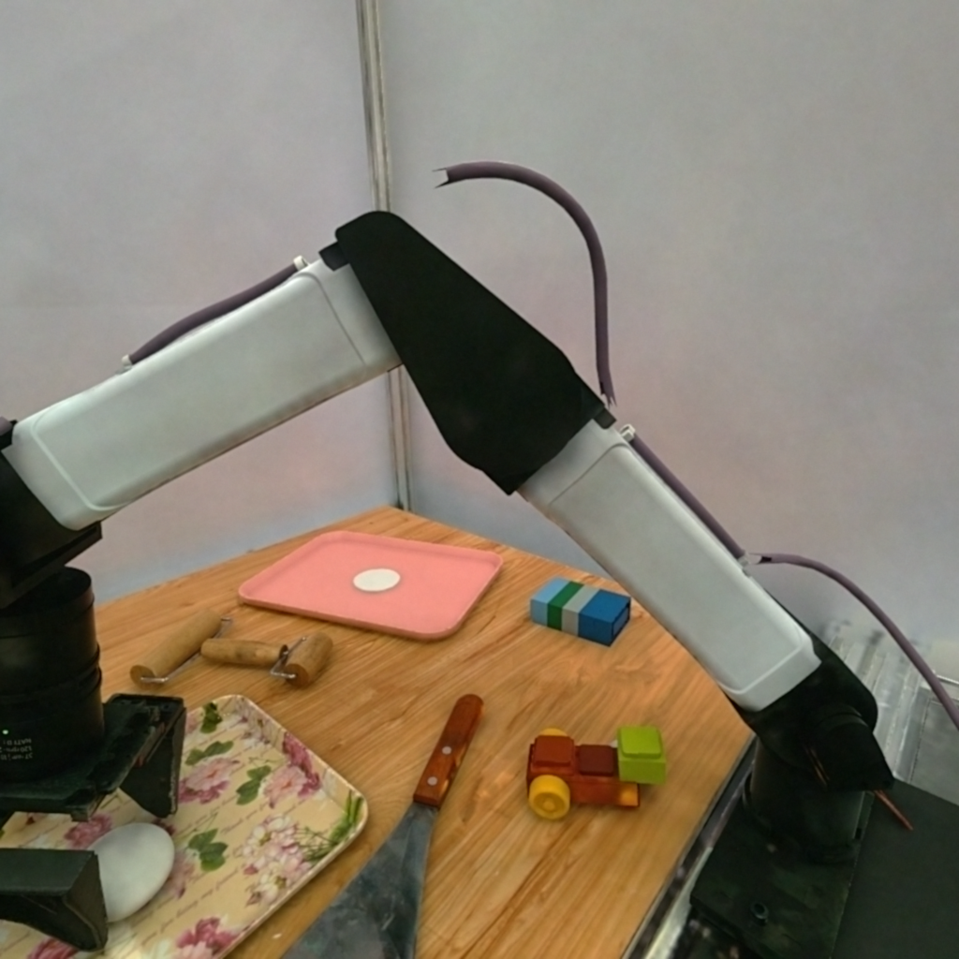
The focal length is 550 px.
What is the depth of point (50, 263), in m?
0.643
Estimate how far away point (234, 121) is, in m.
0.760
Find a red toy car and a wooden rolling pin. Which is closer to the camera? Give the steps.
Red toy car: at (634, 750), depth ≈ 39.5 cm
Wooden rolling pin: at (198, 634), depth ≈ 60.9 cm
Compare the depths: 39.5 < 60.9
Answer: red toy car
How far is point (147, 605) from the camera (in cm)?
71.7
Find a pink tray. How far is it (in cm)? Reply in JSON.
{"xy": [317, 582], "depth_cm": 75.5}
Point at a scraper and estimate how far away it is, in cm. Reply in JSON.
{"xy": [371, 925], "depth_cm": 33.4}
